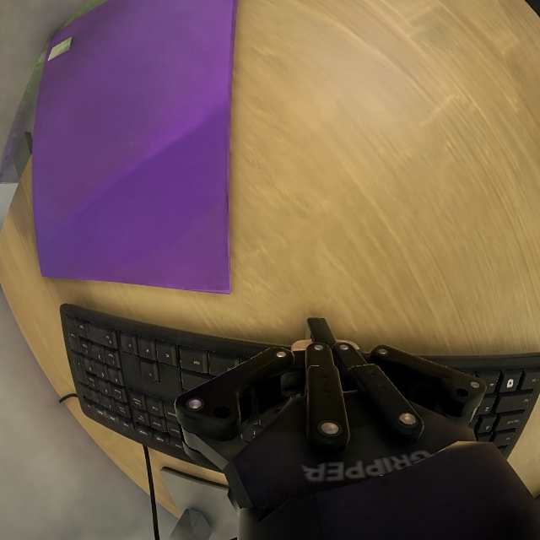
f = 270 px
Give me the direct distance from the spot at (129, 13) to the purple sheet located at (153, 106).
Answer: 12.2 centimetres
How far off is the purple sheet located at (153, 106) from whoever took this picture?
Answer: 15.9 centimetres
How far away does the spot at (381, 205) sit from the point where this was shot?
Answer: 14.8 centimetres
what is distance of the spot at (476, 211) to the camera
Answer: 13.3 centimetres
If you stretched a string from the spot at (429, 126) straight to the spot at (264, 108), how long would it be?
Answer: 10.5 centimetres
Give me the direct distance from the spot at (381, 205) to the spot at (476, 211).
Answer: 6.5 centimetres
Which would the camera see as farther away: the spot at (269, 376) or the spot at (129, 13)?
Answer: the spot at (129, 13)
